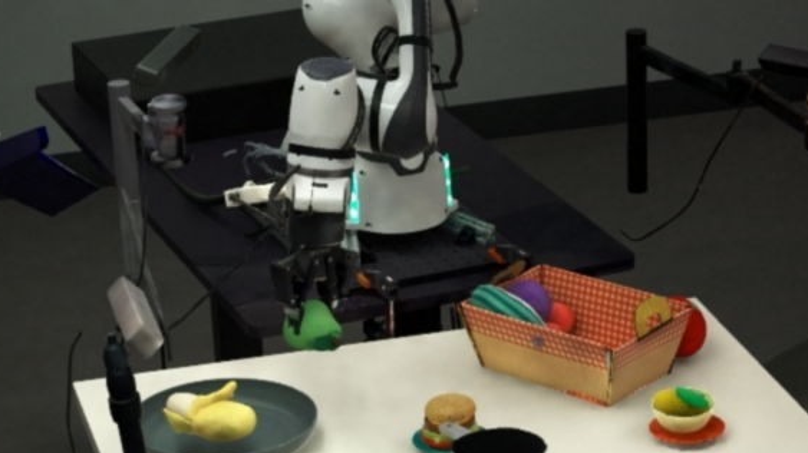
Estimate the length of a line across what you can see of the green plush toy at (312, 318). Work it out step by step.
Real span ~ 6.9 cm
Opposite edges: (312, 299), (312, 351)
Span in the image = 351 - 299 = 52 px
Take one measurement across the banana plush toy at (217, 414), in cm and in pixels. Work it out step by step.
Real span ~ 10.8 cm
Opposite edges: (170, 424), (251, 407)
Span in the image = sqrt((251 - 170)**2 + (424 - 407)**2) = 83 px
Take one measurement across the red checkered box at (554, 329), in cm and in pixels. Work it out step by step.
Real span ~ 30.2 cm
Opposite edges: (458, 303), (674, 362)
Span in the image = sqrt((674 - 458)**2 + (362 - 303)**2) = 224 px
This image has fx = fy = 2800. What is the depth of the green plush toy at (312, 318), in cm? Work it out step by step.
Depth = focal length * real span / span in the image = 2800 * 6.9 / 52 = 371.5 cm
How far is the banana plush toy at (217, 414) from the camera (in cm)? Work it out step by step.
Depth = focal length * real span / span in the image = 2800 * 10.8 / 83 = 364.3 cm
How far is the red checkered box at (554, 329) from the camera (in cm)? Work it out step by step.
Depth = focal length * real span / span in the image = 2800 * 30.2 / 224 = 377.5 cm
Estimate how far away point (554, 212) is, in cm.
427.9
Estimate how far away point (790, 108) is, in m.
4.02
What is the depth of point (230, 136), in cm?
467.1
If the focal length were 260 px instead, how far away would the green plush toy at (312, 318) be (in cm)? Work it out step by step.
Depth = focal length * real span / span in the image = 260 * 6.9 / 52 = 34.5 cm
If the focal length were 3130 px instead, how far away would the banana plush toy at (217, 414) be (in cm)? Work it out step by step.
Depth = focal length * real span / span in the image = 3130 * 10.8 / 83 = 407.3 cm
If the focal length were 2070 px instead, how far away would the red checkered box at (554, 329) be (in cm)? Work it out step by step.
Depth = focal length * real span / span in the image = 2070 * 30.2 / 224 = 279.1 cm
